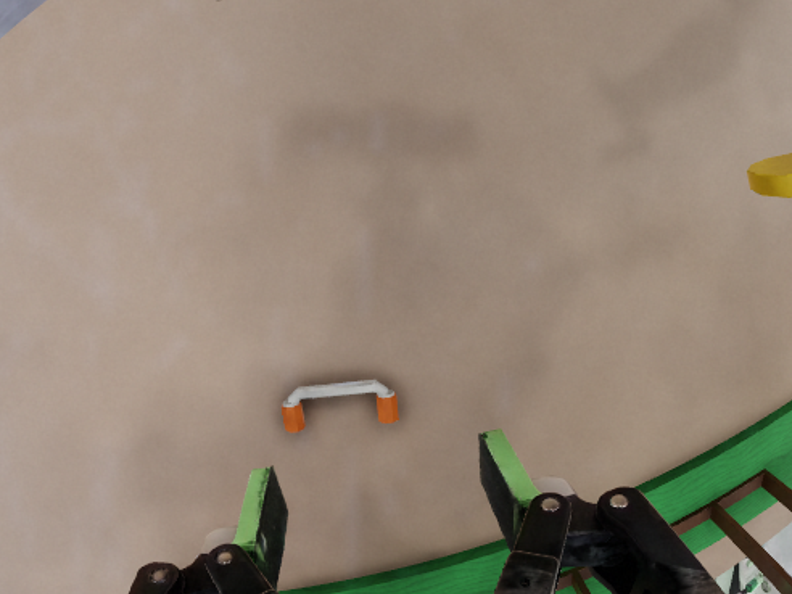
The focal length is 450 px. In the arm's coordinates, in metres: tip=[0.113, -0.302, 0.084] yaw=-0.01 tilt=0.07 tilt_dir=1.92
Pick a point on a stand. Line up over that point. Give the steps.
Stand: at (702, 512)
Spot straight below the gripper: (372, 394)
Offset right in the picture ≈ 0.217 m
Offset up in the picture ≈ -0.136 m
Picture right, in the arm's axes = (cos(yaw), sin(yaw)) = (cos(-0.01), sin(-0.01)) = (1.000, -0.010)
Picture up, in the arm's axes = (-sin(yaw), cos(yaw)) = (0.010, 1.000)
Move = offset right × picture right + offset up × picture up = 0.217 × (1.000, -0.010) + (-0.136) × (0.010, 1.000) = (0.216, -0.138) m
New position = tip + move = (0.113, -0.302) + (0.216, -0.138) = (0.329, -0.440) m
Distance to move = √(0.216² + (-0.138)²) = 0.256 m
Lined up already (within 0.02 m)? 0.256 ≥ 0.02, so no
